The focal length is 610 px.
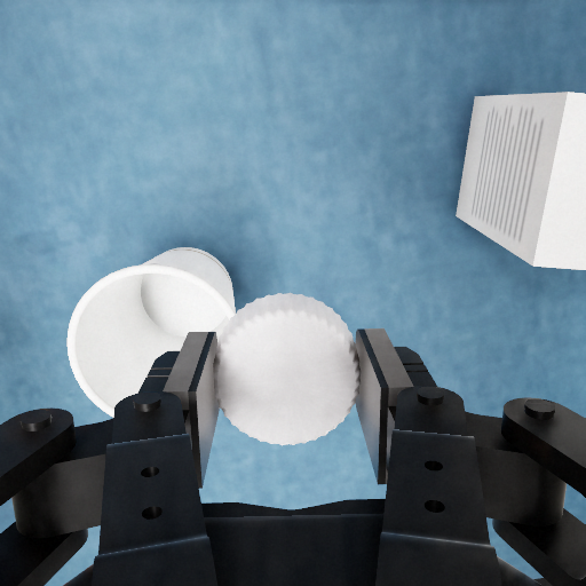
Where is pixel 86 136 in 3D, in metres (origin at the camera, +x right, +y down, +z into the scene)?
(-0.108, -0.081, 0.319)

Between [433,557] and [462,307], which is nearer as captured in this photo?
[433,557]

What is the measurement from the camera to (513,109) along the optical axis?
26.0cm

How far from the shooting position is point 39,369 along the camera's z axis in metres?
0.357

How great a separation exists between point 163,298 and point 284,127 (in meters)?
0.114

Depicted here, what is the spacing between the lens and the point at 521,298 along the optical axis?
0.348 meters

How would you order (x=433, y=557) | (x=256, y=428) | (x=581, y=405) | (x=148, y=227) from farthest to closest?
1. (x=581, y=405)
2. (x=148, y=227)
3. (x=256, y=428)
4. (x=433, y=557)

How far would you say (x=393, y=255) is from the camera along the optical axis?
34.0cm

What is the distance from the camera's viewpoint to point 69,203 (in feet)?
1.080

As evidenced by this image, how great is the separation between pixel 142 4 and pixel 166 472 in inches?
11.03

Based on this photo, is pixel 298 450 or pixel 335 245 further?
pixel 298 450

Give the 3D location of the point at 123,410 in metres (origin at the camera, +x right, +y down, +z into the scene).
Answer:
(-0.031, 0.021, 0.111)

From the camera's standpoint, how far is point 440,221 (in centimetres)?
33.4

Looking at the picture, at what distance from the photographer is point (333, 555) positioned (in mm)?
76

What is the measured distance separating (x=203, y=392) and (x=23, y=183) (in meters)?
0.246

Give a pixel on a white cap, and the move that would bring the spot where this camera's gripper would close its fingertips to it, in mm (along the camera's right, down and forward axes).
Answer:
(293, 392), offset (2, 4, -5)

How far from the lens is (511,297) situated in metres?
0.348

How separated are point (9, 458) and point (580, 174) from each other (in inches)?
8.02
